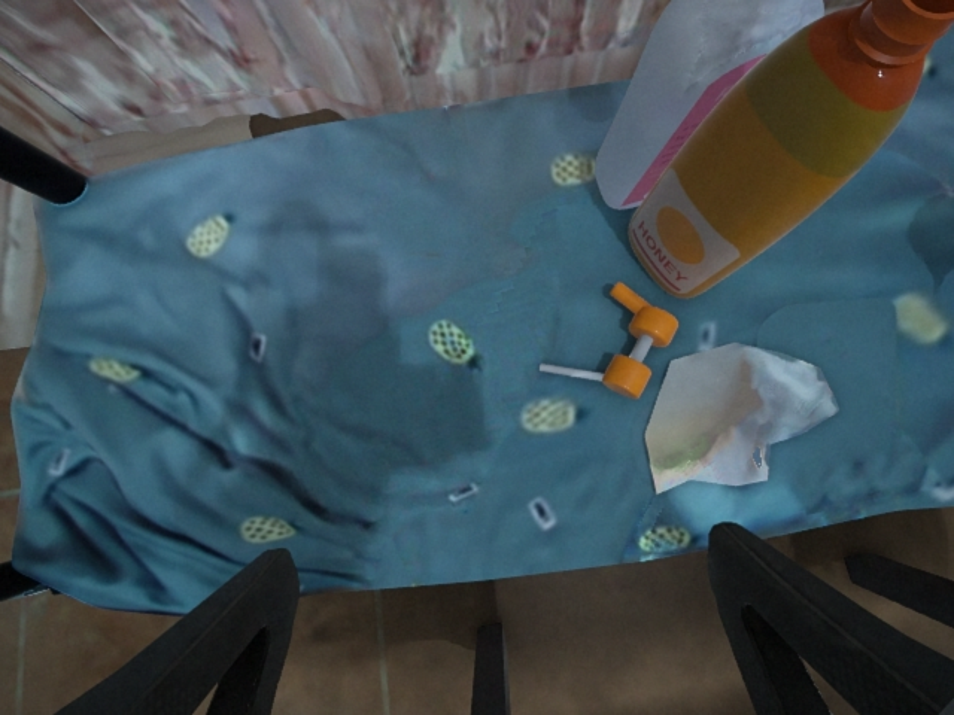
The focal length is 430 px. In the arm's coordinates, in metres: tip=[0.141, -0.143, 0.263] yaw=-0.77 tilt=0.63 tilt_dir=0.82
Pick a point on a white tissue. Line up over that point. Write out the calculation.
White tissue: pixel (741, 405)
Where the gripper would land: (495, 462)
Gap right in the picture ≈ 0.190 m
Gap up in the picture ≈ 0.034 m
Picture right, in the arm's axes = (cos(yaw), sin(yaw)) = (cos(-0.77), sin(-0.77)) = (0.718, -0.696)
Picture up, in the arm's axes = (-sin(yaw), cos(yaw)) = (0.696, 0.718)
Move = gap right × picture right + gap up × picture up = 0.190 × (0.718, -0.696) + 0.034 × (0.696, 0.718) = (0.160, -0.108) m
Goal = tip + move = (0.141, -0.143) + (0.160, -0.108) = (0.301, -0.251) m
Length of the move = √(0.160² + (-0.108)²) = 0.193 m
Lined up to begin with (within 0.02 m)? 0.193 ≥ 0.02, so no
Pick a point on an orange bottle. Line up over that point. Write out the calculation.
Orange bottle: pixel (743, 161)
Where the gripper would land: (495, 462)
Gap right in the picture ≈ 0.128 m
Gap up in the picture ≈ 0.149 m
Picture right, in the arm's axes = (cos(yaw), sin(yaw)) = (cos(-0.77), sin(-0.77)) = (0.718, -0.696)
Picture up, in the arm's axes = (-sin(yaw), cos(yaw)) = (0.696, 0.718)
Move = gap right × picture right + gap up × picture up = 0.128 × (0.718, -0.696) + 0.149 × (0.696, 0.718) = (0.196, 0.018) m
Goal = tip + move = (0.141, -0.143) + (0.196, 0.018) = (0.337, -0.125) m
Length of the move = √(0.196² + 0.018²) = 0.197 m
Lined up to begin with (within 0.02 m)? 0.197 ≥ 0.02, so no
